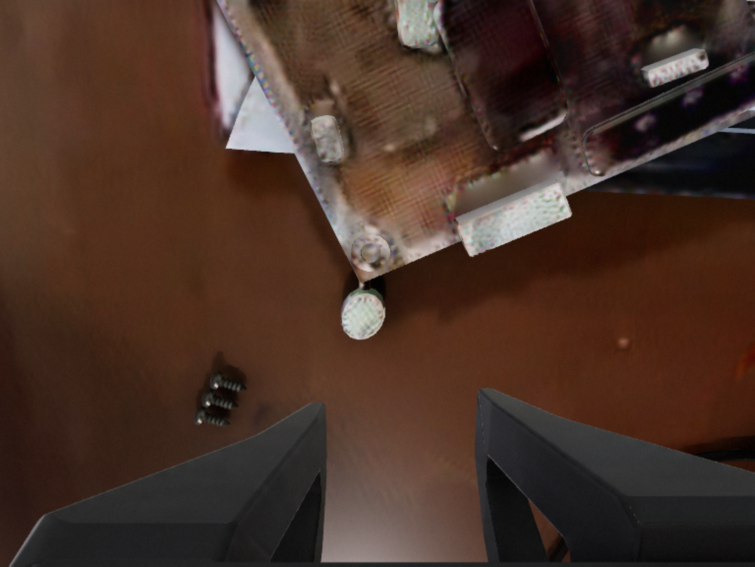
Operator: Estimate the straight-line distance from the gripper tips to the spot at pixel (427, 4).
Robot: Approx. 80 mm.
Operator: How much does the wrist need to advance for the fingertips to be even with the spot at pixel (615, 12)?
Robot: Approx. 33 mm.
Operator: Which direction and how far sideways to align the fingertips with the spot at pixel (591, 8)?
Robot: 37 mm to the right.
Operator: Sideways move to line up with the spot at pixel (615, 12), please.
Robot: 42 mm to the right.
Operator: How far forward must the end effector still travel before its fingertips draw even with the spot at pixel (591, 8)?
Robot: Approx. 33 mm.
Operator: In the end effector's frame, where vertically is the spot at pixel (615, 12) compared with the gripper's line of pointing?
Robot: 73 mm up.
